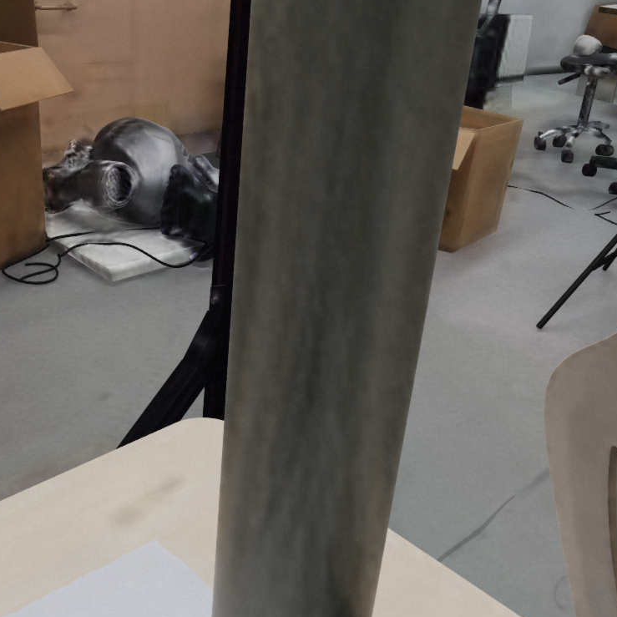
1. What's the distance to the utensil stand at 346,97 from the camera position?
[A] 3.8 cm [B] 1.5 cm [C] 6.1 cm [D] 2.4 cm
[C] 6.1 cm
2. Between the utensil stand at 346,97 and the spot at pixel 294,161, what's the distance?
0.7 cm
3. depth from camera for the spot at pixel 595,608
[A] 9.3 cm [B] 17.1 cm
[B] 17.1 cm
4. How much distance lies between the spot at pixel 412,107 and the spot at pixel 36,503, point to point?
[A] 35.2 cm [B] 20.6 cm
[A] 35.2 cm
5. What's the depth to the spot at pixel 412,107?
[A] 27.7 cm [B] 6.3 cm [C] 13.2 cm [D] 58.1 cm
[B] 6.3 cm
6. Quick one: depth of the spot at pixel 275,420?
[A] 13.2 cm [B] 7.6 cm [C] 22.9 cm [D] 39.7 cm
[B] 7.6 cm
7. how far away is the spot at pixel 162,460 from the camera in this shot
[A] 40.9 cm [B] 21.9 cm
[A] 40.9 cm
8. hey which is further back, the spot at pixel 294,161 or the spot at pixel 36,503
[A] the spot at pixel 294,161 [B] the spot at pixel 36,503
[B] the spot at pixel 36,503
